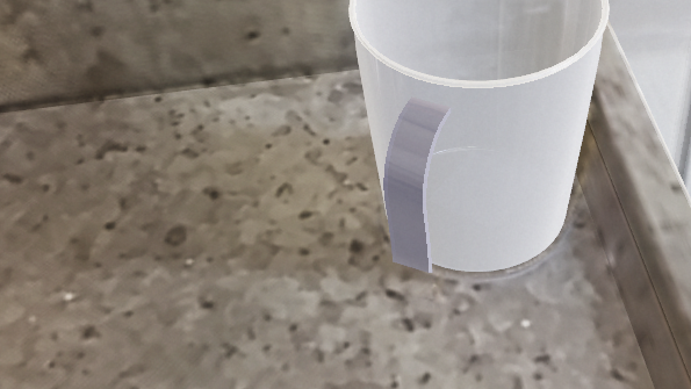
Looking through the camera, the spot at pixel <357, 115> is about 520 mm away.
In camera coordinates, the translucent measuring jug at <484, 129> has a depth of 383 mm.
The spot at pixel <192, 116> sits 527 mm from the camera.
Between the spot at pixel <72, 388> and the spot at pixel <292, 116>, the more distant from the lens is the spot at pixel <292, 116>.
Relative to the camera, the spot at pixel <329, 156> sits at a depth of 502 mm.
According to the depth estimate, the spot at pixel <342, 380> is 418 mm from the camera.
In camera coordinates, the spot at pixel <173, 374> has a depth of 425 mm.
